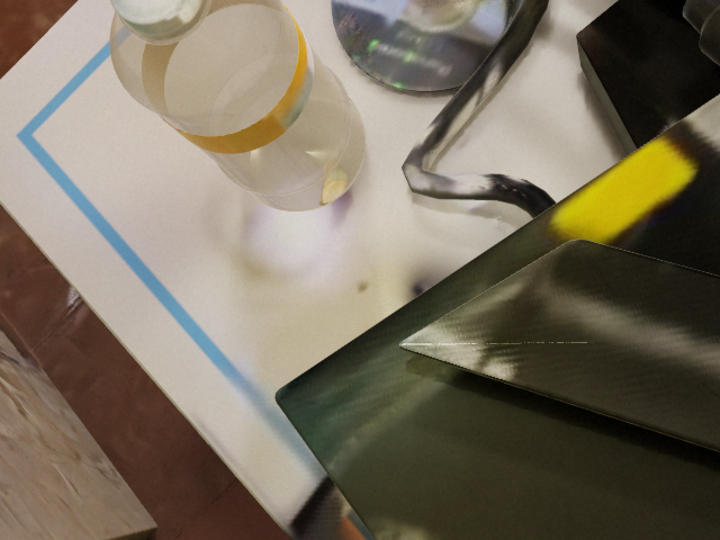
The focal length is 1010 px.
- the surface at [34, 330] or the clear plastic water bottle located at [285, 152] in front: the clear plastic water bottle located at [285, 152]
- the surface at [668, 362] depth estimate: 33.9 centimeters
- the surface at [457, 8] vs the surface at [559, 521] farther: the surface at [457, 8]
